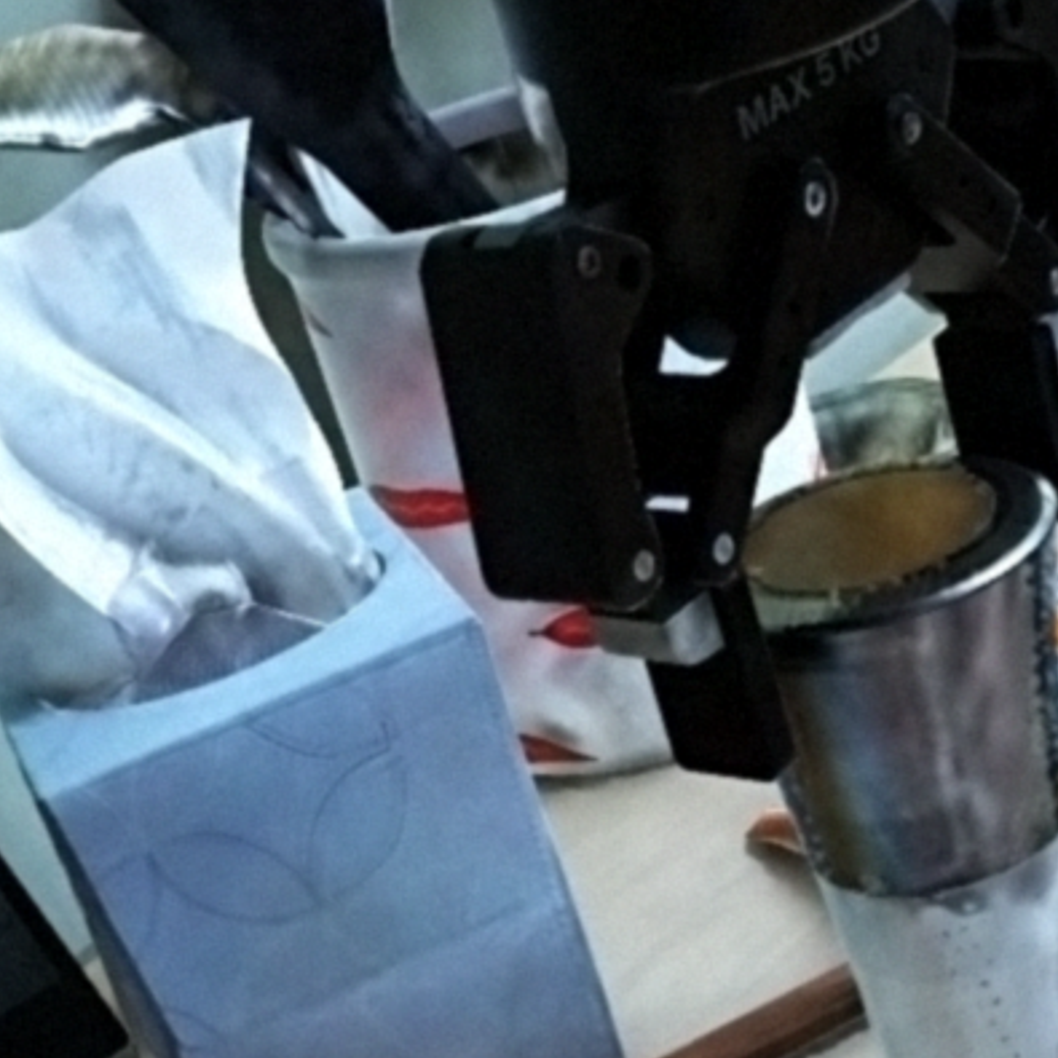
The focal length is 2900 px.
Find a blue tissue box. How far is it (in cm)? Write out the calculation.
Position in the image: (330, 903)
Edges: (93, 945), (527, 766)
Apparent size = sqrt((527 - 93)^2 + (945 - 766)^2) = 469 px
True size ≈ 11.0 cm
Depth = focal length * true size / apparent size = 2900 * 11.0 / 469 = 68.0 cm
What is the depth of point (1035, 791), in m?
0.500
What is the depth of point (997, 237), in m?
0.489
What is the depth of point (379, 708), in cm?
66.7
